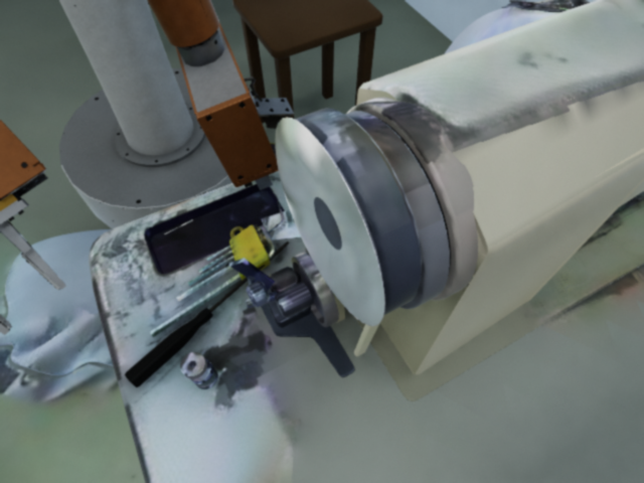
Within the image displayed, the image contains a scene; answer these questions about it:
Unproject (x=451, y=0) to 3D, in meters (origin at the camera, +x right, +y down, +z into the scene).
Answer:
(0.559, -1.041, 1.904)

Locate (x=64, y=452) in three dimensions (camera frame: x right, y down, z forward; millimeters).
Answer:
(-648, 531, 1110)

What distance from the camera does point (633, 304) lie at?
1.505 ft

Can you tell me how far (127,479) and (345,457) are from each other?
940 millimetres

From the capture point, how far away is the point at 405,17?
6.904 feet

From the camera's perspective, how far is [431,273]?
0.23m

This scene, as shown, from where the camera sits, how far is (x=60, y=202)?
152.7 centimetres

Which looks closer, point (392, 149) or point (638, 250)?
point (392, 149)

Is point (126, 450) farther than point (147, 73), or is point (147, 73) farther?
point (126, 450)

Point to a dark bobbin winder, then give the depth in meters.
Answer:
(302, 313), 0.440 meters

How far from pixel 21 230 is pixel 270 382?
4.674 feet

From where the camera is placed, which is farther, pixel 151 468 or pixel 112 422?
pixel 112 422

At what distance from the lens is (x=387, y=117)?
237mm

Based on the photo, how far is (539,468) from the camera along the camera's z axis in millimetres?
379

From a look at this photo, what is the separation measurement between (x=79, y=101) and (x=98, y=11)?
1.11m

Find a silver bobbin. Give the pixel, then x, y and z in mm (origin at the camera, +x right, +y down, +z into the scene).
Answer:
[197, 371], at (-109, 114, 387)

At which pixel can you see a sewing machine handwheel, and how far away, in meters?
[334, 191], 0.213 meters

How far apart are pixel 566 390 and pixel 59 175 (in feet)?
5.60

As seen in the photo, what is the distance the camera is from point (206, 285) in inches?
18.61

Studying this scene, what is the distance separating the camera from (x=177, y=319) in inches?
17.53

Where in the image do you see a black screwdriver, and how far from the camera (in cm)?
(157, 362), 41.3 cm
